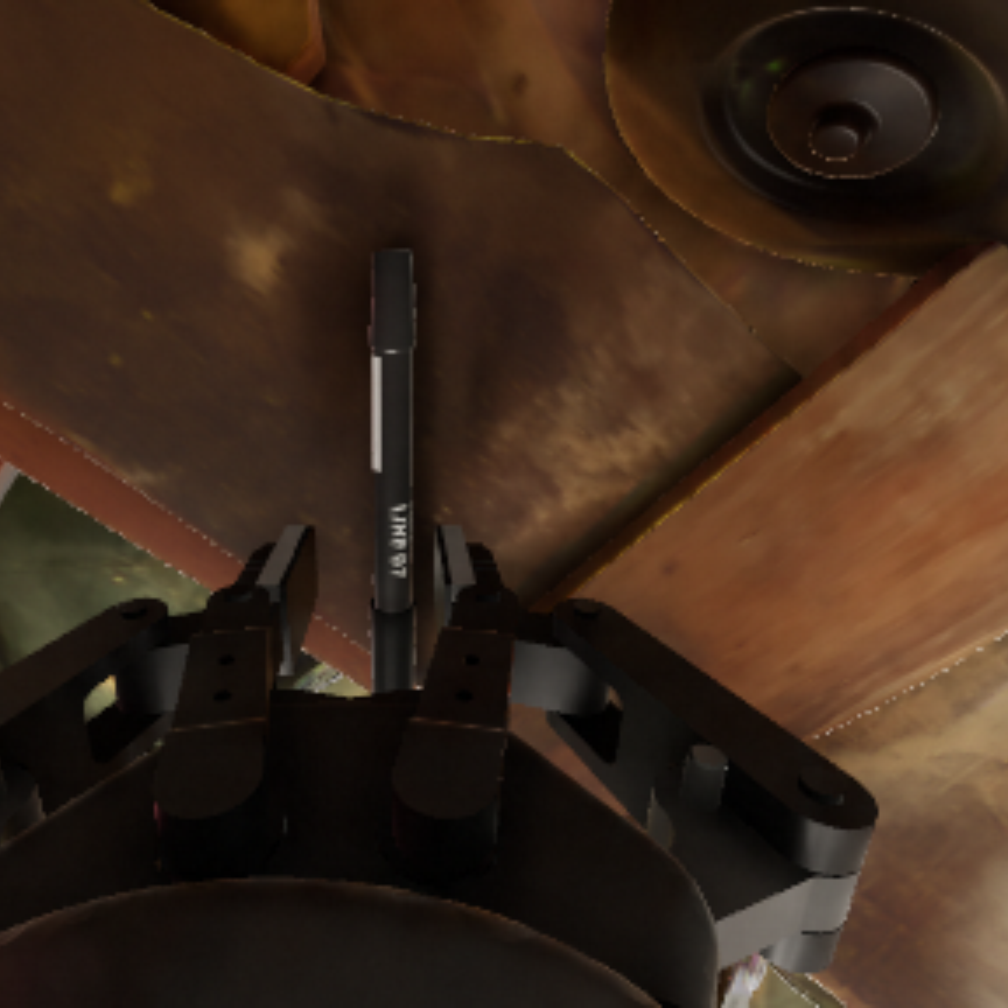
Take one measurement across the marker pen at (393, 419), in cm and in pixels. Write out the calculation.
Real span: about 9.3 cm
Edge pixels: (393, 252), (393, 612)
Span in the image = 612 - 252 = 360 px
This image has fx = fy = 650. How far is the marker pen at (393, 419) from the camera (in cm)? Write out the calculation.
Depth = focal length * real span / span in the image = 650 * 9.3 / 360 = 16.8 cm
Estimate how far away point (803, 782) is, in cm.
7.9
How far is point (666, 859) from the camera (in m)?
0.072
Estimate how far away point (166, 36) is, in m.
0.142
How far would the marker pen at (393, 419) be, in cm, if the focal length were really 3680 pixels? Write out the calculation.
Depth = focal length * real span / span in the image = 3680 * 9.3 / 360 = 95.1 cm
